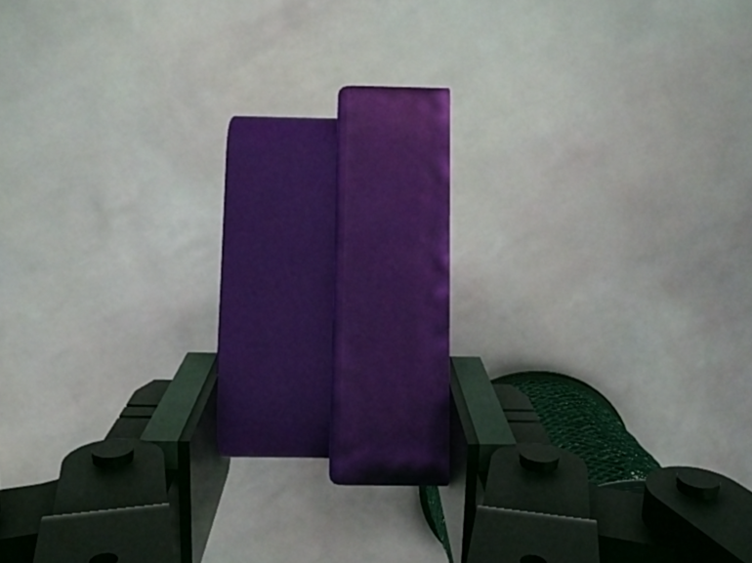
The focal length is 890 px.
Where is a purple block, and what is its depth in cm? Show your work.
Pixel: (332, 366)
Opposite edges: (333, 118), (333, 482)
Size in pixels = 482 - 118 = 364 px
Physical size ≈ 5.9 cm
Depth = focal length × physical size / size in pixels = 890 × 5.9 / 364 = 14.4 cm
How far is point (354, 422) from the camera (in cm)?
13.8
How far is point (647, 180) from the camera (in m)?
0.326
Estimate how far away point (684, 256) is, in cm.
33.6
